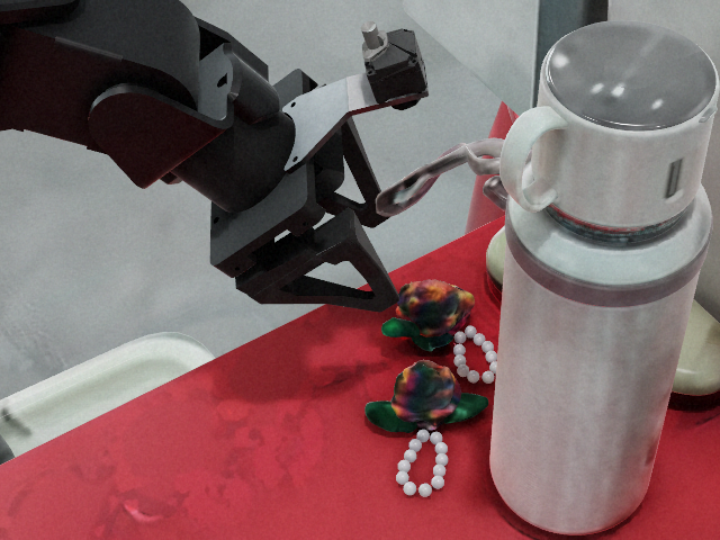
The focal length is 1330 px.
(1) Guess how far the multicoloured yarn flower at (428, 303) is from the lens. [meters] Tell me briefly.
Solution: 0.749m from the camera.
(2) how far away is the white thermos bottle at (594, 323) from the camera in this shot
[meters] Tell me briefly.
Solution: Close to 0.547m.
(3) depth from camera for the point at (521, 129)
[meters] Tell me briefly.
Solution: 0.489m, roughly.
(4) What's the depth to the point at (653, 397) in meters? Answer in a sentence.
Solution: It's 0.597m away.
